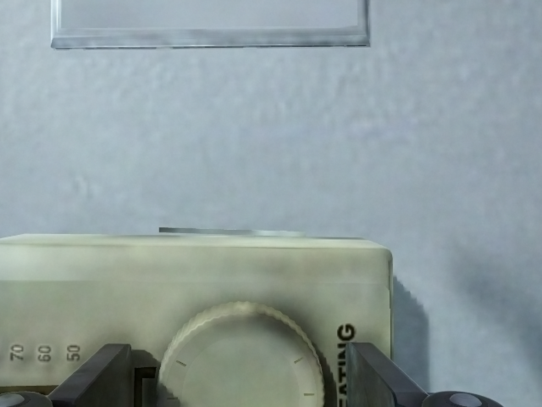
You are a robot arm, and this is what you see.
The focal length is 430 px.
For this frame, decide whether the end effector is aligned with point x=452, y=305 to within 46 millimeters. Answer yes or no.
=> no
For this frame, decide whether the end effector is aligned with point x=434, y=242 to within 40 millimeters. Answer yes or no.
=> no
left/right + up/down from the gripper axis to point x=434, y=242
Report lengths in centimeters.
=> 6.9 centimeters to the right / 3.5 centimeters up
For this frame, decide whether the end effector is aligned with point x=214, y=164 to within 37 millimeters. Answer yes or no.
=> no
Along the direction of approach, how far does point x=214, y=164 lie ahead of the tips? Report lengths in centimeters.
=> roughly 3.9 centimeters
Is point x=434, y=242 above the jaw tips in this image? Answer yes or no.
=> yes
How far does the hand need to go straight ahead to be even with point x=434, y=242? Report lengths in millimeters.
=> roughly 40 millimeters
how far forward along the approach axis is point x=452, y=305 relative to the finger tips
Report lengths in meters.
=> roughly 0.041 meters
